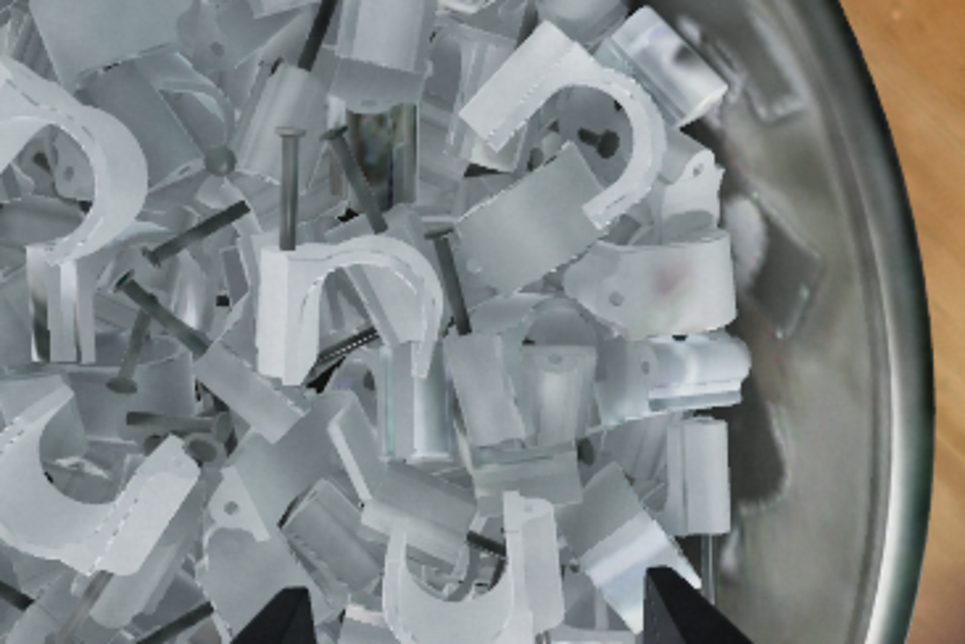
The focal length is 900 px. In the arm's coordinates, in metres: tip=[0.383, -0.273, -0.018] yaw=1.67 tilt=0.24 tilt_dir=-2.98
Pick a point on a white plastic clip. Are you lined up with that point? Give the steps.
White plastic clip: at (486, 621)
Where the gripper would land: (480, 505)
Error right in the picture ≈ 0.000 m
Error up in the picture ≈ -0.007 m
Picture right, in the arm's axes = (cos(yaw), sin(yaw)) = (cos(1.67), sin(1.67)) = (-0.099, 0.995)
Picture up, in the arm's axes = (-sin(yaw), cos(yaw)) = (-0.995, -0.099)
Move = error right · picture right + error up · picture up = 0.000 · (-0.099, 0.995) + (-0.007) · (-0.995, -0.099) = (0.007, 0.001) m
Target = tip + move = (0.383, -0.273) + (0.007, 0.001) = (0.390, -0.272) m
Length of the move = √(0.007² + 0.001²) = 0.007 m
Lined up (within 0.02 m)? 0.007 < 0.02, so yes
